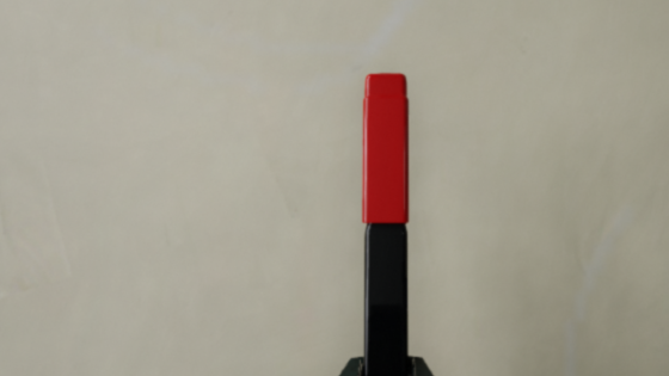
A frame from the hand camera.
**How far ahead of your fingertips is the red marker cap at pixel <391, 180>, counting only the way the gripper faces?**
2.3 centimeters

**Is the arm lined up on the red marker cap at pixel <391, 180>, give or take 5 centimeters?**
yes

